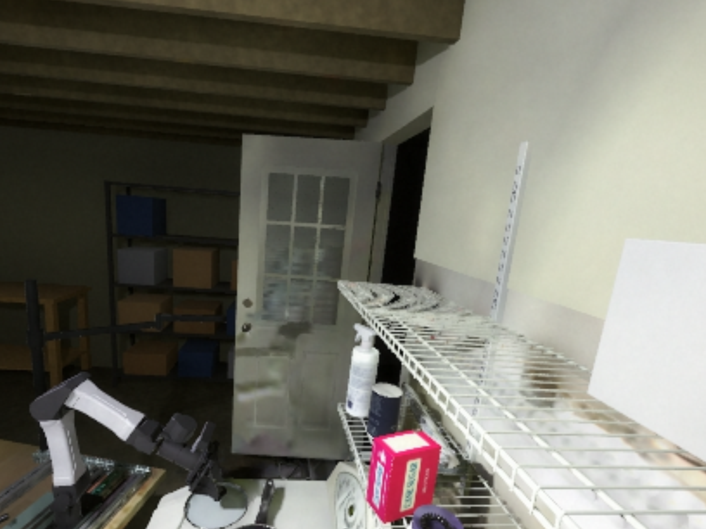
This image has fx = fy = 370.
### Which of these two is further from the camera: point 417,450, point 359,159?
point 359,159

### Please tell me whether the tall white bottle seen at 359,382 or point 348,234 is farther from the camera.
point 348,234

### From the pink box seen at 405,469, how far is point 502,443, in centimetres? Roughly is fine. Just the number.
31

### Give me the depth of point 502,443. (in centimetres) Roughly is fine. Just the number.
88

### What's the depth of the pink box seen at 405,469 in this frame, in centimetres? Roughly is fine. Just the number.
70

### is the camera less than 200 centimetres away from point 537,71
yes

